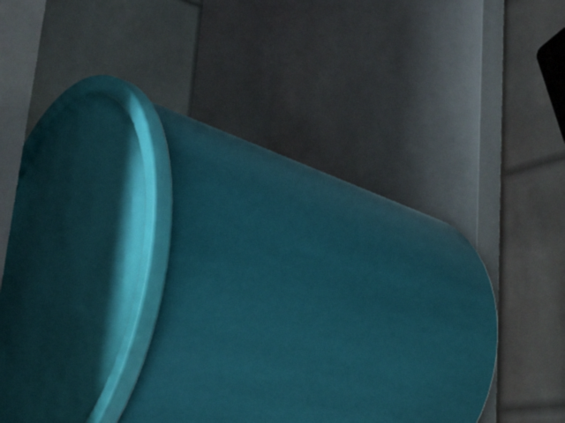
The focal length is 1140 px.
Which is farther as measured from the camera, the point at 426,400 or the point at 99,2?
the point at 99,2

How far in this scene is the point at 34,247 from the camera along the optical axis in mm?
958

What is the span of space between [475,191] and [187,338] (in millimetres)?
381

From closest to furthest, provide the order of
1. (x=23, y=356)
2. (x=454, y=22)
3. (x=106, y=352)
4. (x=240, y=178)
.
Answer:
(x=106, y=352), (x=240, y=178), (x=23, y=356), (x=454, y=22)

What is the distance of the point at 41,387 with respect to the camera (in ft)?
2.896

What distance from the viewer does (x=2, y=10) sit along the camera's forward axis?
779mm

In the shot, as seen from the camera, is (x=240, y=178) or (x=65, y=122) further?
(x=65, y=122)

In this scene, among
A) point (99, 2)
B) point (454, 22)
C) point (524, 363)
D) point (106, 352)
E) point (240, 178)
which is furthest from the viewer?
point (99, 2)

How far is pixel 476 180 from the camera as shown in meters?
1.070

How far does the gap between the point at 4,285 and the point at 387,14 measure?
520mm

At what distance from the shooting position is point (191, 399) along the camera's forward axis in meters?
0.817

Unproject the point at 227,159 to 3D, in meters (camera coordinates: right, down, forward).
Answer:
(-0.042, -0.040, 0.873)

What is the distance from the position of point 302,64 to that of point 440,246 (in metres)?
0.435

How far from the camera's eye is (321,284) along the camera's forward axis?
2.869ft

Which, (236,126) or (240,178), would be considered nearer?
(240,178)

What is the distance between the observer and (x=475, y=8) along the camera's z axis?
3.698 ft

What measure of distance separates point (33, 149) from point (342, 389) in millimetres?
349

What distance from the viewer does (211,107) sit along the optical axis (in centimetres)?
153.1

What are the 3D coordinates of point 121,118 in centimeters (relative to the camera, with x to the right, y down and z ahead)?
(-12.4, -7.1, 87.4)

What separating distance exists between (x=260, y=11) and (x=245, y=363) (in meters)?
0.747

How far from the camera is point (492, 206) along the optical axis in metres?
1.071

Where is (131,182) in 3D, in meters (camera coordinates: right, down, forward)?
(-0.110, -0.021, 0.833)

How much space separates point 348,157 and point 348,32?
15.6 centimetres
